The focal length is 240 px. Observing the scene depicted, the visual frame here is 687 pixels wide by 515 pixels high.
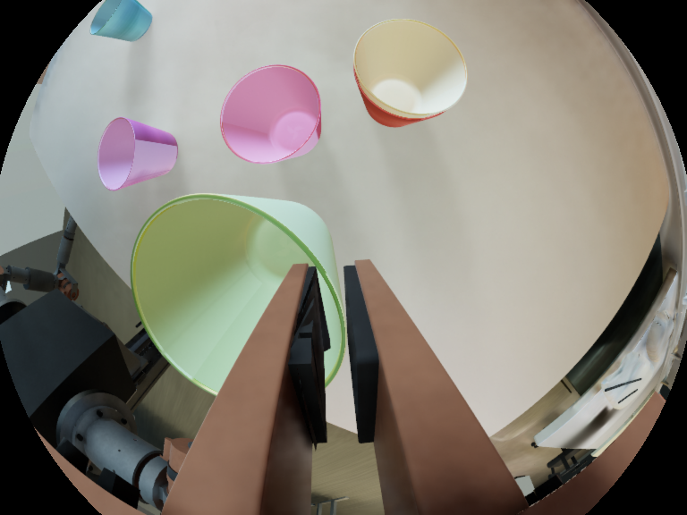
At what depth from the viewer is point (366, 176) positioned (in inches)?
9.18

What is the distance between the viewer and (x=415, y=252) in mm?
256

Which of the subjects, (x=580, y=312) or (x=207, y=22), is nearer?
(x=207, y=22)

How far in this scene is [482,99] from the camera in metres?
0.20

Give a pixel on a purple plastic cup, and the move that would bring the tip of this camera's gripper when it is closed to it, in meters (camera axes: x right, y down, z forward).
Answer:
(128,156), offset (-0.253, -0.133, 0.123)

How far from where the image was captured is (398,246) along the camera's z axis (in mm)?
255

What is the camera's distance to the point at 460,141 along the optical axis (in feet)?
0.70

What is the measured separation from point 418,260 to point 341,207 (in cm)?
10.1

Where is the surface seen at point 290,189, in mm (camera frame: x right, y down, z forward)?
(-55, -71, 240)

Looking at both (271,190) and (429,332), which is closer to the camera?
(271,190)

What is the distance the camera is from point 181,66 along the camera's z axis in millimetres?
189

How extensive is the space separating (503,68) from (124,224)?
21.63 inches

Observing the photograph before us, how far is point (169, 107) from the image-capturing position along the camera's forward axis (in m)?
0.21

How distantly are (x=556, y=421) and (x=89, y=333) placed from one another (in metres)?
1.23

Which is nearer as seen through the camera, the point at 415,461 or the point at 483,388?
the point at 415,461

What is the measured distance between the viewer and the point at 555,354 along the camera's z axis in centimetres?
30.5

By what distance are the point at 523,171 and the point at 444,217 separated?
12.1 centimetres

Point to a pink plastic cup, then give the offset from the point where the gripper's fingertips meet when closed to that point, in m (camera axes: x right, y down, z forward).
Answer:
(273, 105), offset (-0.063, -0.156, 0.124)

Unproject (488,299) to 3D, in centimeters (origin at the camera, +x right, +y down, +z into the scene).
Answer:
(18.7, 5.5, 27.2)

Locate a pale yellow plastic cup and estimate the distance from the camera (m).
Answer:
(389, 63), 0.161 m

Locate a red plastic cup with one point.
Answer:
(403, 118)
